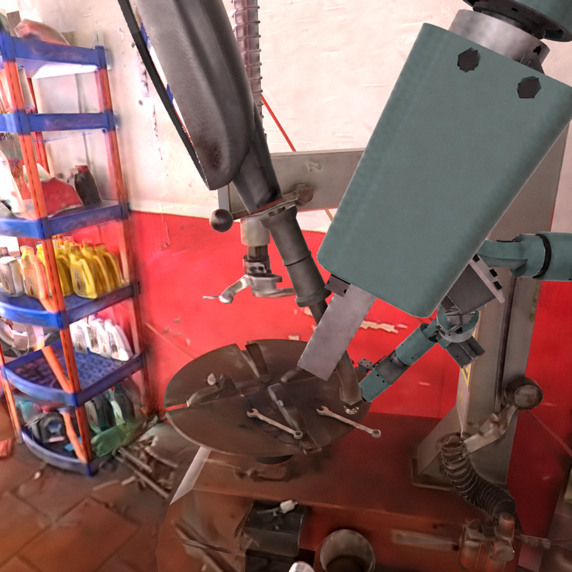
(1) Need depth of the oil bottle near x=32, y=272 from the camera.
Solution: 187.2 centimeters
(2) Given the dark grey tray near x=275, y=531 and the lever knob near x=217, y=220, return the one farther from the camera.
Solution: the dark grey tray
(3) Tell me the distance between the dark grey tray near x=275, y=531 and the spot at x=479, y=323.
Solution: 67.3 centimeters
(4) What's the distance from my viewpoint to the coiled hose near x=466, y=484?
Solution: 110.0 centimeters
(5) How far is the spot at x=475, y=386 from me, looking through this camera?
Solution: 107.4 centimeters
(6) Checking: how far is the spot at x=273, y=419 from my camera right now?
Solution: 111.2 centimeters
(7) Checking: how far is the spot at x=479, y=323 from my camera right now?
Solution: 102.0 centimeters
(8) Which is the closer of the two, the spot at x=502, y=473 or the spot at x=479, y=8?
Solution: the spot at x=479, y=8
